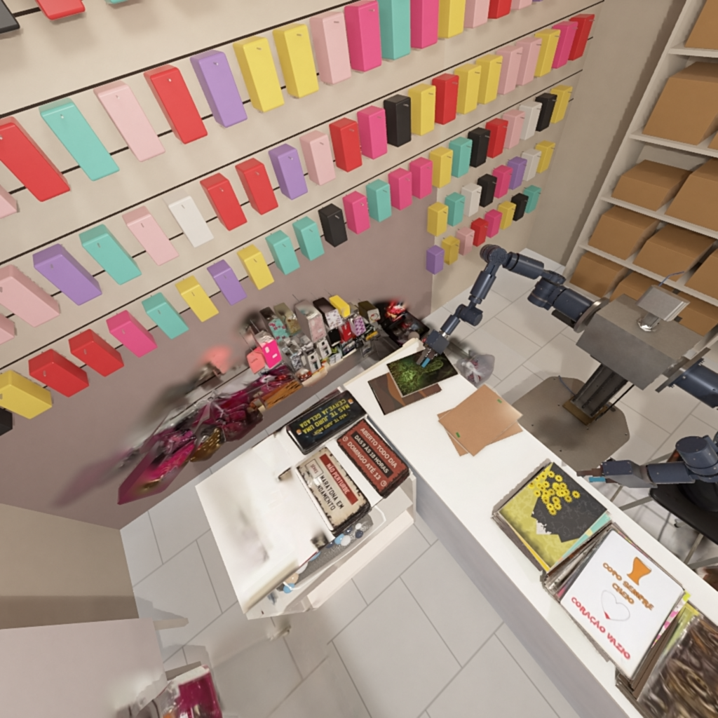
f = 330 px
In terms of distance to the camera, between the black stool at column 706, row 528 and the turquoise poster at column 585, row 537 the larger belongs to the black stool.
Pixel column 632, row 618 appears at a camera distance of 0.899 m.
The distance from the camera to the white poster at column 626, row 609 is 0.911 m.
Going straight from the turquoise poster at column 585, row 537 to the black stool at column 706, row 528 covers 0.737 m.
